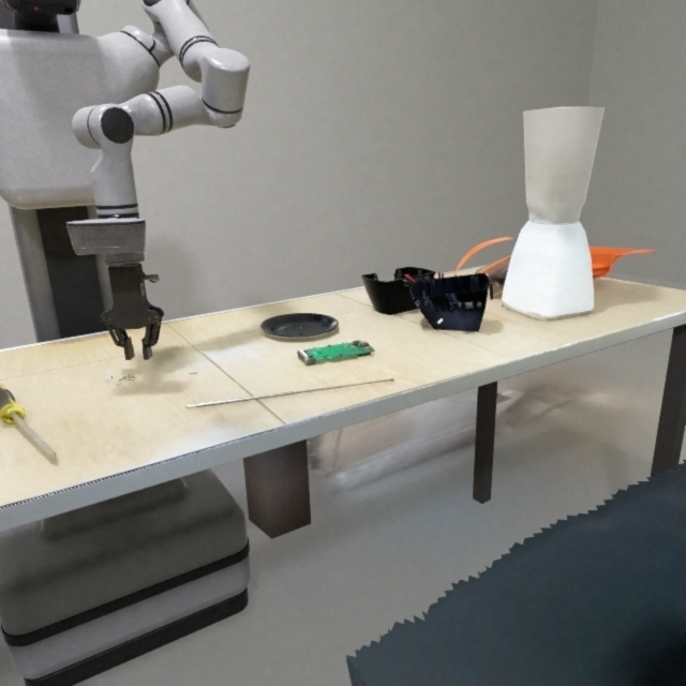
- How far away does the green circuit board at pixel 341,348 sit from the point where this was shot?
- Roughly 0.98 m.
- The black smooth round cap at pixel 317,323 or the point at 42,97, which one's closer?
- The point at 42,97 is in front.
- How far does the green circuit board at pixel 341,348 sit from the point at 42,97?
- 0.62 m
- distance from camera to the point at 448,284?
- Estimated at 1.12 m.
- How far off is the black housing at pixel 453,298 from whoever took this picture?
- The black housing at pixel 453,298 sits about 1.04 m away.
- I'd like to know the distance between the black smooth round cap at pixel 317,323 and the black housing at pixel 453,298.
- About 0.27 m.
